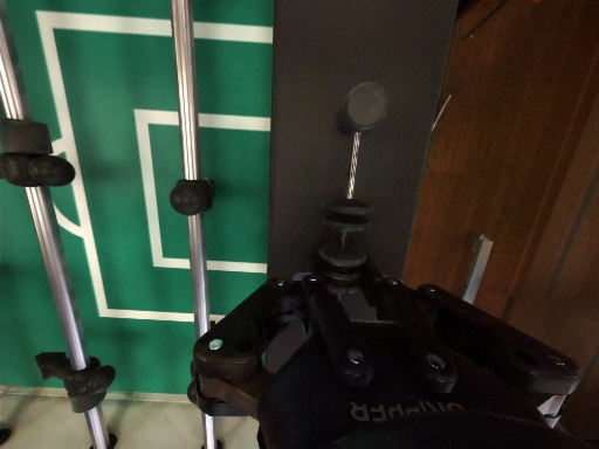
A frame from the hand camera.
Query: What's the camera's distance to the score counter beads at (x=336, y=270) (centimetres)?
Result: ~15 cm
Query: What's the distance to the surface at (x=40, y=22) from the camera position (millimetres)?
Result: ~234 mm
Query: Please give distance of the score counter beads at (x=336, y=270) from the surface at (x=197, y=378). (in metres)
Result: ~0.10 m
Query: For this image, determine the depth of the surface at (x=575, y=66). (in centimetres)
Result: ~87 cm
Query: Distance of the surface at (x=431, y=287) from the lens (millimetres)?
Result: ~120 mm
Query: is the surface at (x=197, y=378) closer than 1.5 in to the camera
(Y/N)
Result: N
